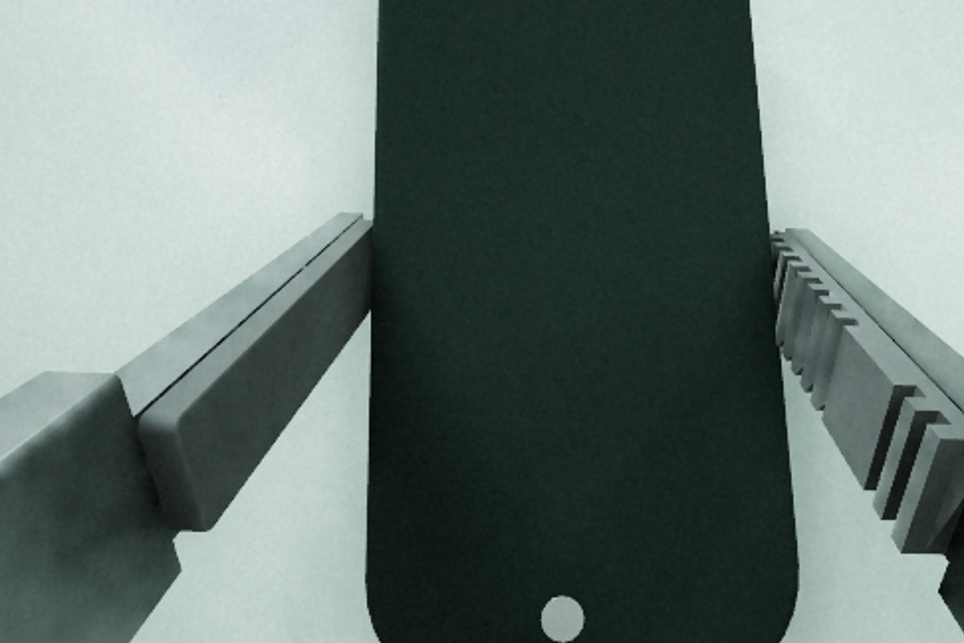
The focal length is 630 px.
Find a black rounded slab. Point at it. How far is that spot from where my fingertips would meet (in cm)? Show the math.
Where the fingertips would meet: pixel (573, 260), depth ≈ 10.0 cm
Black rounded slab: pixel (592, 441), depth ≈ 8.6 cm
Forward = object depth - fingertip depth = 8.6 - 10.0 = -1.4 cm
Right of the fingertips ≈ 0.3 cm
Down from the fingertips ≈ 2.6 cm
Total distance = √(forward² + right² + down²) = √((-1.4)² + 0.3² + 2.6²) = 3.0 cm
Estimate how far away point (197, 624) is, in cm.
10.7
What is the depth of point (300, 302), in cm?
6.9
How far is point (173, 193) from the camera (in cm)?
12.0
